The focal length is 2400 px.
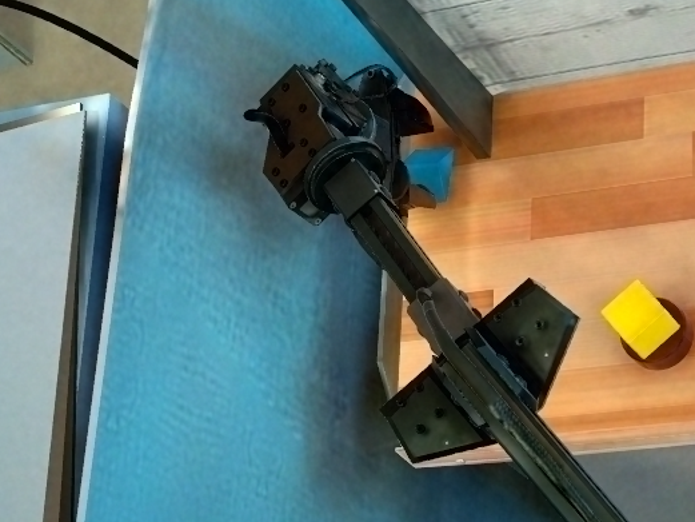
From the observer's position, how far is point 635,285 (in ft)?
4.68

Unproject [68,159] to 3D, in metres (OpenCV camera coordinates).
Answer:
(-0.172, -0.063, 1.483)

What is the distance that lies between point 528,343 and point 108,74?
132.2 centimetres

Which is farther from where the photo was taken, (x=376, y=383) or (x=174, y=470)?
(x=376, y=383)

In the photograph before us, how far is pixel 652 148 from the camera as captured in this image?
1.51 m

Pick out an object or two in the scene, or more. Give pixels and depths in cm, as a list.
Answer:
- yellow cube (626, 310): 142.3 cm

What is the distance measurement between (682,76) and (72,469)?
17.98 inches

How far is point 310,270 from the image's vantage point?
5.229 feet

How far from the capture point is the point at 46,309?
56.96 inches

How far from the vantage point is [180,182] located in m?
1.50

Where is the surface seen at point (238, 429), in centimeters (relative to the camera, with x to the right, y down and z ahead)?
(-6.9, 10.5, 150.6)

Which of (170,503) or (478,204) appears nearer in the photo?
(170,503)

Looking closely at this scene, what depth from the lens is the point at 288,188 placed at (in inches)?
53.50

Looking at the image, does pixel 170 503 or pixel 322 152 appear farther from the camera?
pixel 170 503

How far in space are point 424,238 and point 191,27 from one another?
203mm

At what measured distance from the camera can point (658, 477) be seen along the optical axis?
5.132 feet

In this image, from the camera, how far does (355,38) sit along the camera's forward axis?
5.522ft

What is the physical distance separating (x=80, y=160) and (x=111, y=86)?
970mm
